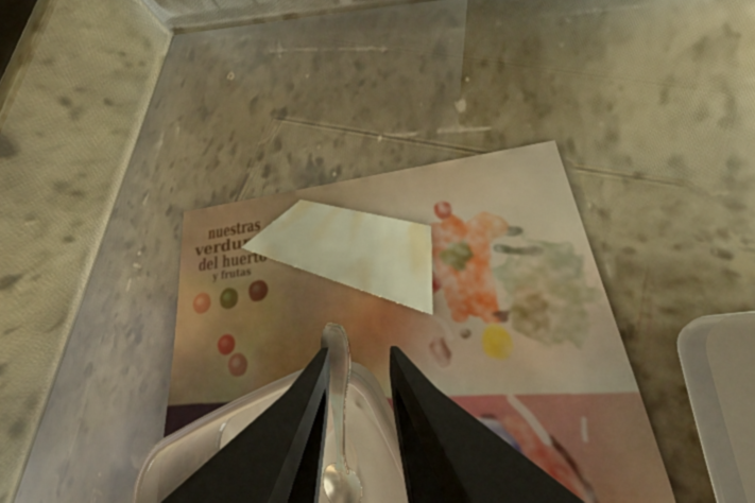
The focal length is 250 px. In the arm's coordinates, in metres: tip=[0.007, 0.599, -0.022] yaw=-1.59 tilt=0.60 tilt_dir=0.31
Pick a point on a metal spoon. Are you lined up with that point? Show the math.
Metal spoon: pixel (340, 484)
Spot straight below the gripper: (377, 338)
Error right in the picture ≈ -0.023 m
Error up in the picture ≈ -0.078 m
Picture right, in the arm's axes = (cos(yaw), sin(yaw)) = (cos(-1.59), sin(-1.59)) = (-0.019, -1.000)
Picture up, in the arm's axes = (-sin(yaw), cos(yaw)) = (1.000, -0.019)
Move = error right × picture right + error up × picture up = -0.023 × (-0.019, -1.000) + (-0.078) × (1.000, -0.019) = (-0.078, 0.024) m
Target = tip + move = (0.007, 0.599) + (-0.078, 0.024) = (-0.071, 0.623) m
Distance to move = √((-0.078)² + 0.024²) = 0.082 m
Lined up (within 0.02 m)? 0.082 ≥ 0.02, so no
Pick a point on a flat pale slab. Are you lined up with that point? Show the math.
Flat pale slab: pixel (382, 253)
Spot straight below the gripper: (377, 338)
Error right in the picture ≈ 0.006 m
Error up in the picture ≈ 0.056 m
Picture right, in the arm's axes = (cos(yaw), sin(yaw)) = (cos(-1.59), sin(-1.59)) = (-0.019, -1.000)
Picture up, in the arm's axes = (-sin(yaw), cos(yaw)) = (1.000, -0.019)
Move = error right × picture right + error up × picture up = 0.006 × (-0.019, -1.000) + 0.056 × (1.000, -0.019) = (0.056, -0.007) m
Target = tip + move = (0.007, 0.599) + (0.056, -0.007) = (0.063, 0.592) m
Distance to move = √(0.056² + (-0.007)²) = 0.056 m
Lined up (within 0.02 m)? 0.056 ≥ 0.02, so no
